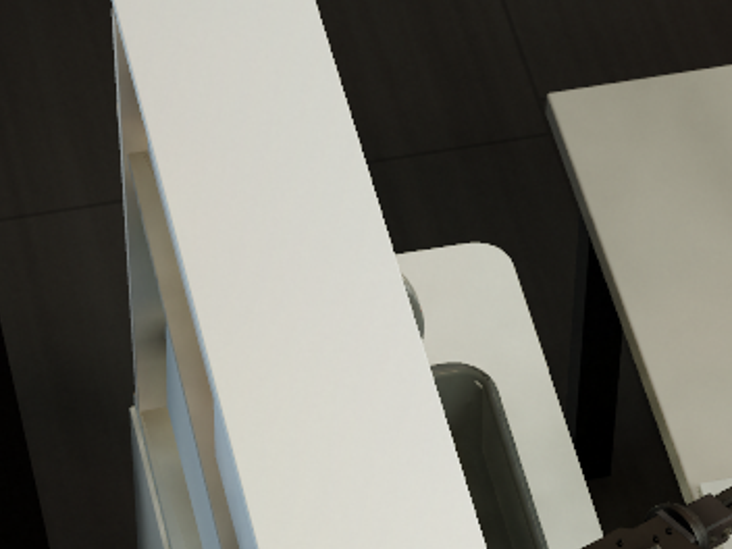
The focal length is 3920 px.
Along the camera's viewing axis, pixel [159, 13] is 2.52 m out.
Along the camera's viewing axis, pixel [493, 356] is 2.86 m out.
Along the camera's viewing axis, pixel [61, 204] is 3.72 m out.
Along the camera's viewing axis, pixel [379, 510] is 2.25 m out.
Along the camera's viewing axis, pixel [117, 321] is 3.62 m out.
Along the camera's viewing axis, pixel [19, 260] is 3.67 m out.
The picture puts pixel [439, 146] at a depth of 3.78 m.
